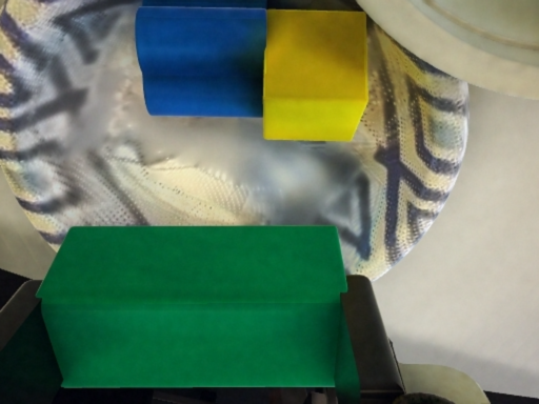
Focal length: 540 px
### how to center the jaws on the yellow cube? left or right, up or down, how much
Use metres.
right: 0.025, up: 0.041

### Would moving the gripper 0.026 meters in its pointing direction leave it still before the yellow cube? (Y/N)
Y.

